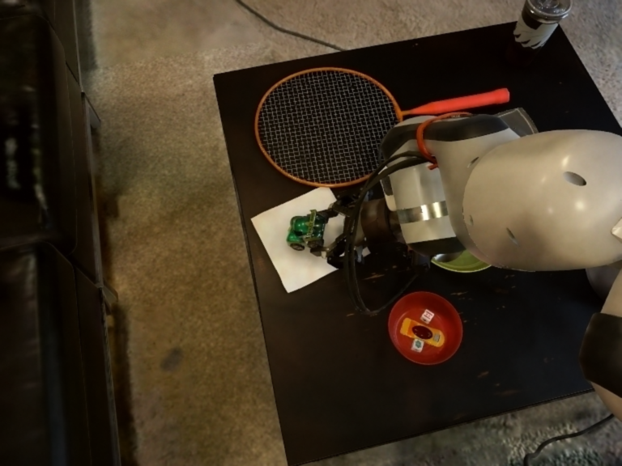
| farther-by the cup near (523, 40) vs the small toy car near (415, 332) | 20.5 cm |
| depth at the spot at (365, 450) | 117.0 cm |
| distance the spot at (536, 69) to the small toy car near (415, 332) | 66.9 cm |
| camera depth of the spot at (536, 69) | 113.3 cm |
| the spot at (186, 357) range from camera | 125.7 cm |
| the spot at (186, 357) ↔ the cup near (523, 40) distance | 103.3 cm |
